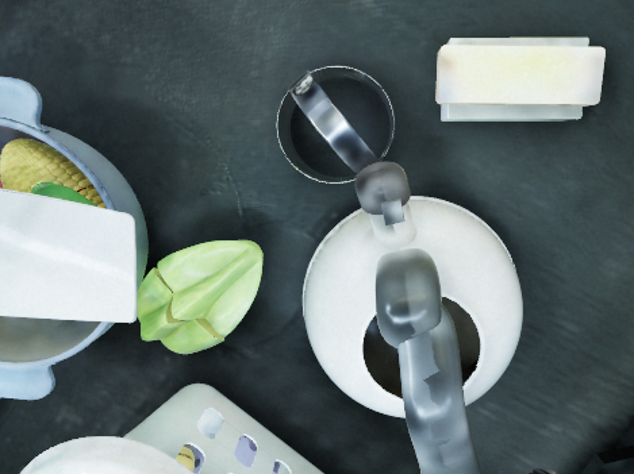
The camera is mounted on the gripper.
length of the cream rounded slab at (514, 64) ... 78 millimetres
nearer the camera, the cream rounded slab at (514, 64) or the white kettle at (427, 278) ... The white kettle
